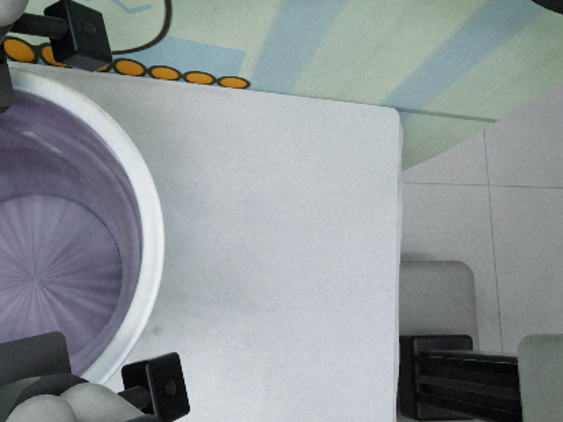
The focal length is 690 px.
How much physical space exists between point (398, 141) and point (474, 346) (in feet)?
2.345

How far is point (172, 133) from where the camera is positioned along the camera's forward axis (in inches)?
33.44

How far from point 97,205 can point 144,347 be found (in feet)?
0.616

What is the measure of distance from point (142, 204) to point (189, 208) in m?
0.348

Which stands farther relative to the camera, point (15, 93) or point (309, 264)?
point (309, 264)

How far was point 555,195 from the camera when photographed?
177.6 cm

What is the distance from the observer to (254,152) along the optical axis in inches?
34.10

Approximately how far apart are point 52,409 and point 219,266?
498 millimetres

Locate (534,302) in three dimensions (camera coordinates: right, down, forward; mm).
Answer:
(616, 222, 1714)

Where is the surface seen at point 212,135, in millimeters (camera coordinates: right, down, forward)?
(-87, -95, 859)

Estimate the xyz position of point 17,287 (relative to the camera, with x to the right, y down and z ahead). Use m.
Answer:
(-0.285, 0.083, 0.737)

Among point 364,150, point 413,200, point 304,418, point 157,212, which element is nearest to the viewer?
point 157,212

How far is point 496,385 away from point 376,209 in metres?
0.375

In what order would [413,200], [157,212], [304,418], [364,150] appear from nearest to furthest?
1. [157,212]
2. [304,418]
3. [364,150]
4. [413,200]

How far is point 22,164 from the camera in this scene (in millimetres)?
657

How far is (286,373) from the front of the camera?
82.7 cm

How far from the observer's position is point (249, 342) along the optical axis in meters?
0.825

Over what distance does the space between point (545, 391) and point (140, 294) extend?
44.3 centimetres

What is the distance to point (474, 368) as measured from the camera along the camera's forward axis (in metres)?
1.096

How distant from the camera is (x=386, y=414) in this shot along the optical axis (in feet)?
2.764

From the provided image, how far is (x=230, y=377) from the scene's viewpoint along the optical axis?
81.3 cm

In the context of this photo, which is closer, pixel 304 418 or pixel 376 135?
pixel 304 418

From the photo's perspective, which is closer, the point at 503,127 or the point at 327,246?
the point at 327,246
